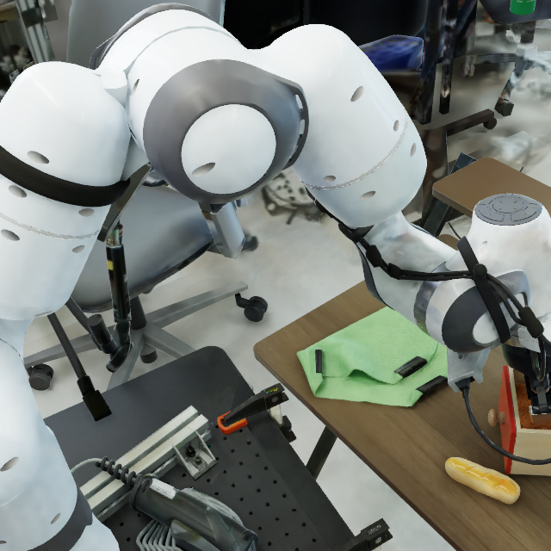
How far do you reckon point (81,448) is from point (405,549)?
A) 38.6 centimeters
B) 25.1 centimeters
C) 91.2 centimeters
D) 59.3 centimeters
C
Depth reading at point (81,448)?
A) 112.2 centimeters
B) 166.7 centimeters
A
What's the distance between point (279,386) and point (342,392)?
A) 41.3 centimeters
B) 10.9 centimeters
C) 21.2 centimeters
B
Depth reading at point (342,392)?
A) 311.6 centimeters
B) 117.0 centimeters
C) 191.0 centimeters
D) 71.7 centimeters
B
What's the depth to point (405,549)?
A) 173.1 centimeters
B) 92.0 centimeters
A
